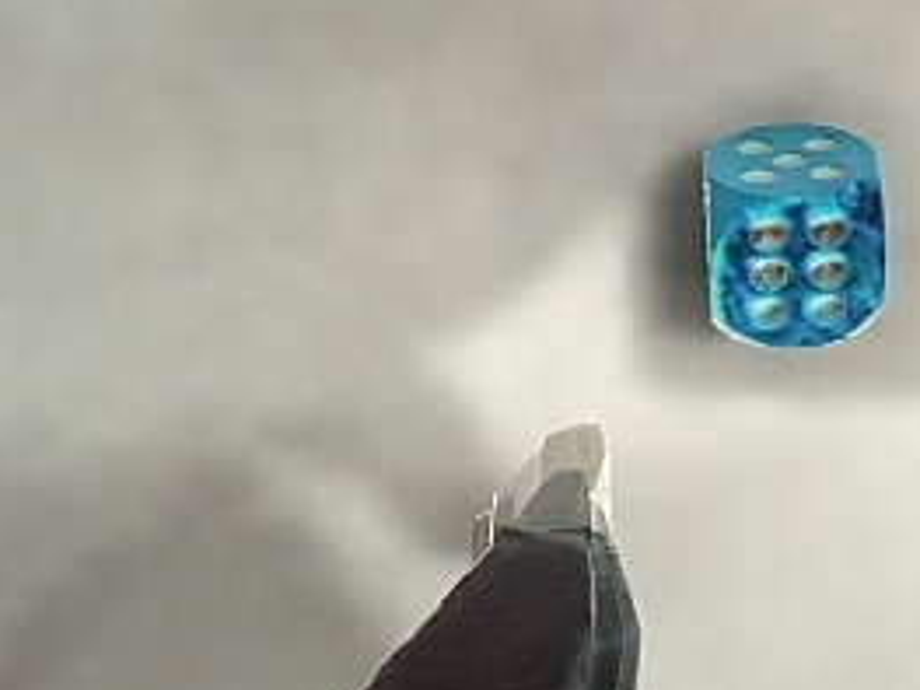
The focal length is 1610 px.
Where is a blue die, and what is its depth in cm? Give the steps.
Location: (827, 278)
Edges: (791, 123), (800, 346)
Apparent size = sqrt((800 - 791)^2 + (346 - 123)^2) = 223 px
Actual size: about 1.7 cm
Depth = focal length * actual size / apparent size = 1610 * 1.7 / 223 = 12.3 cm
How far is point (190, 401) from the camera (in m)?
0.130
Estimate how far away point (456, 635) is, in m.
0.066
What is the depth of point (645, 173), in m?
0.121
